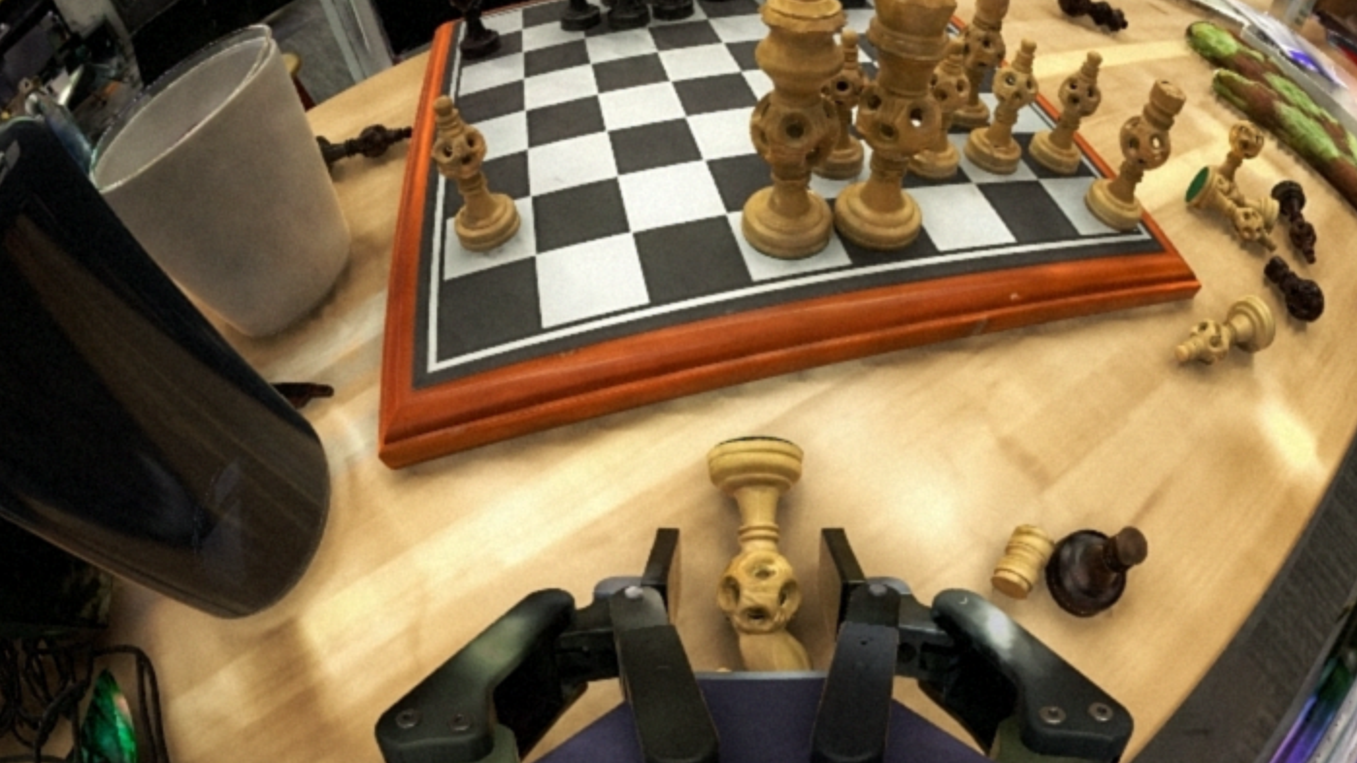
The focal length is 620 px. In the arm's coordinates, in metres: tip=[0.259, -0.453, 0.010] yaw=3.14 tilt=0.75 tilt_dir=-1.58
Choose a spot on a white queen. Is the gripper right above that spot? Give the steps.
White queen: at (767, 226)
Going straight down, the gripper lands at: (751, 558)
Gap right in the image ≈ 0.007 m
Gap up in the image ≈ 0.121 m
Image right, in the arm's axes = (cos(yaw), sin(yaw)) = (cos(3.14), sin(3.14)) = (-1.000, 0.002)
Image up, in the arm's axes = (-sin(yaw), cos(yaw)) = (-0.002, -1.000)
Move = gap right × image right + gap up × image up = 0.007 × (-1.000, 0.002) + 0.121 × (-0.002, -1.000) = (-0.007, -0.121) m
Goal = tip + move = (0.259, -0.453) + (-0.007, -0.121) = (0.252, -0.574) m
Length of the move = √((-0.007)² + (-0.121)²) = 0.121 m
Lined up (within 0.02 m)? 0.121 ≥ 0.02, so no
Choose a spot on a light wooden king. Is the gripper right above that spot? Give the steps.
Light wooden king: at (915, 30)
Going straight down, the gripper lands at: (751, 558)
Gap right in the image ≈ 0.049 m
Gap up in the image ≈ 0.126 m
Image right, in the arm's axes = (cos(yaw), sin(yaw)) = (cos(3.14), sin(3.14)) = (-1.000, 0.002)
Image up, in the arm's axes = (-sin(yaw), cos(yaw)) = (-0.002, -1.000)
Move = gap right × image right + gap up × image up = 0.049 × (-1.000, 0.002) + 0.126 × (-0.002, -1.000) = (-0.049, -0.126) m
Goal = tip + move = (0.259, -0.453) + (-0.049, -0.126) = (0.210, -0.579) m
Length of the move = √((-0.049)² + (-0.126)²) = 0.135 m
Lined up (within 0.02 m)? 0.135 ≥ 0.02, so no
